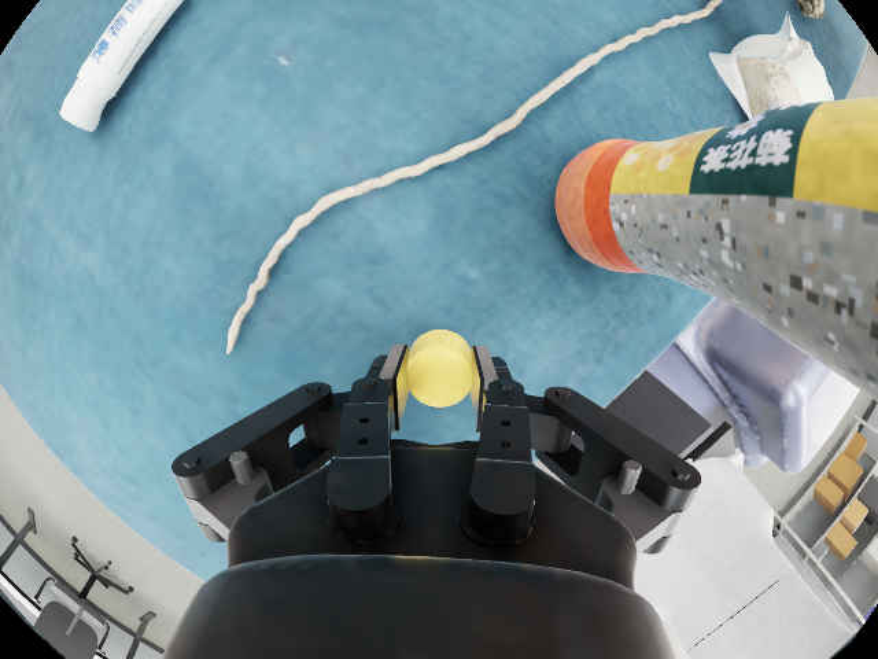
TCP approach distance the beige cord: 38 mm.
the beige cord horizontal side vs hand: Right.
in-hand camera vertical offset from the gripper axis to the beige cord: Up: 160 mm.
